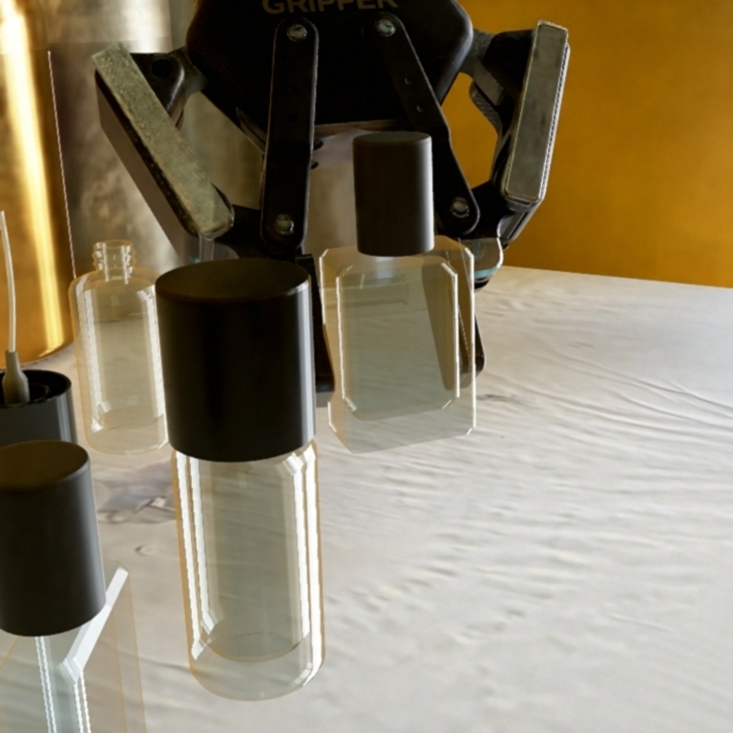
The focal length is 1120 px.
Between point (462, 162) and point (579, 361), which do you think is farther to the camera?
point (462, 162)

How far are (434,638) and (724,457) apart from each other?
5.53 inches

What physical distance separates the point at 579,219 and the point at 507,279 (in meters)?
0.10

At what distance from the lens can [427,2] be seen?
32.7 cm

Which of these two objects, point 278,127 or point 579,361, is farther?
point 579,361

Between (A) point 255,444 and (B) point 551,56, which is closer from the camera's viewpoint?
(A) point 255,444

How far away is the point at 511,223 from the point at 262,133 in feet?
0.24

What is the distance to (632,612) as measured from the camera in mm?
280

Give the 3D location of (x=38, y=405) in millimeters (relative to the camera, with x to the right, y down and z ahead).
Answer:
(-94, 11, 321)

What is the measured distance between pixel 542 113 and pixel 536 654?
148mm

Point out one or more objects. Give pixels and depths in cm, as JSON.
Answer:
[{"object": "round bottle", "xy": [269, 525], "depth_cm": 23.4}, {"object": "square bottle", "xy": [418, 323], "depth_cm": 27.9}]

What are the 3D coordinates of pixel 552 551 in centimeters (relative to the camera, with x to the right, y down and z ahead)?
(5.1, 5.1, 31.0)

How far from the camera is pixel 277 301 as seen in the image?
0.22 meters

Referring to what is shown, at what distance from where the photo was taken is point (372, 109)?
12.33 inches

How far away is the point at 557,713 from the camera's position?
24.4 cm

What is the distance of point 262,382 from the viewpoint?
223mm

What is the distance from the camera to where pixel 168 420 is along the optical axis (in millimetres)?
235

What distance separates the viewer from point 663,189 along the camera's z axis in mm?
614
